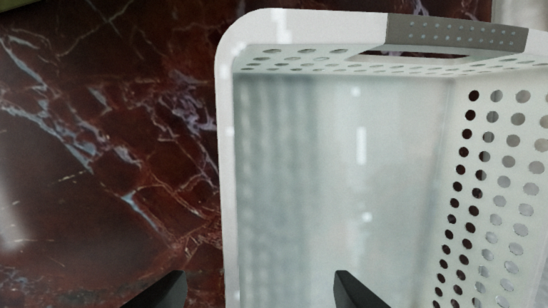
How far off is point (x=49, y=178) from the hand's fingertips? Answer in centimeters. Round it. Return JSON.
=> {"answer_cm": 14}
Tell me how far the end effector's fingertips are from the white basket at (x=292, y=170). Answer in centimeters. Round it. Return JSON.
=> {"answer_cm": 11}
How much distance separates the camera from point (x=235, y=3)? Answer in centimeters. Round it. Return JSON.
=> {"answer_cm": 16}
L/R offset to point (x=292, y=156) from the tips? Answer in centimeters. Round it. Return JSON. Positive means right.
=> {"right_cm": 2}
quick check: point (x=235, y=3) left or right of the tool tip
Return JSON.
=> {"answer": "left"}
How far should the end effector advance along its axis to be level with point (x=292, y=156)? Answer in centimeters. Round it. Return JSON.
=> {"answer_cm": 10}
